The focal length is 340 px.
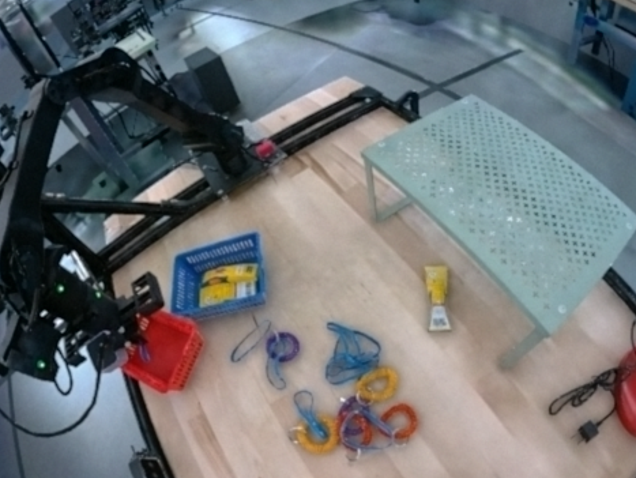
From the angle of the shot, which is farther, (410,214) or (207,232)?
(207,232)

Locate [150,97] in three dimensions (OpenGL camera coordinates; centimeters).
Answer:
(-23.3, 20.3, -41.0)

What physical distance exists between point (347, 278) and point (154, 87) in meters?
0.404

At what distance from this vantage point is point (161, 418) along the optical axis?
429mm

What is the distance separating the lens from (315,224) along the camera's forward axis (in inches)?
22.87

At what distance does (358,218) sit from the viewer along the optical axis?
22.39 inches

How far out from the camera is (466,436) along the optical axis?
0.342 metres

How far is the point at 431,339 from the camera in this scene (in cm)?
42.7

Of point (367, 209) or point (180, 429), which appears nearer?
point (180, 429)

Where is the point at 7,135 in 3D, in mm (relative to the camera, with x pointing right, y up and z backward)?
(-1819, 662, -1347)

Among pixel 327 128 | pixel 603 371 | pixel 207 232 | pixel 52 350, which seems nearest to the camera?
pixel 52 350

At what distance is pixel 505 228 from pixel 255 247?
372 millimetres

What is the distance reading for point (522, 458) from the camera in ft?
1.002

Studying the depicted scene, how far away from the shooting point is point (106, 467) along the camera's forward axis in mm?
1104

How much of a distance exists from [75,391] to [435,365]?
6.109ft

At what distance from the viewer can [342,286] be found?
1.645 ft

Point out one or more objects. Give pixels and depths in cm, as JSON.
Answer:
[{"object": "light green mesh shelf", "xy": [519, 296], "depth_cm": 28.5}, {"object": "small yellow package", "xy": [435, 300], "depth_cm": 43.3}, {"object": "yellow spiral plastic bracelet", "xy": [301, 432], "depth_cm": 38.0}, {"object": "red spiral plastic bracelet", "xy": [398, 409], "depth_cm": 37.4}, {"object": "blue basket", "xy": [189, 267], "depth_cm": 55.3}]

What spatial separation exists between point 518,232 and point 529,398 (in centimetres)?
22.2
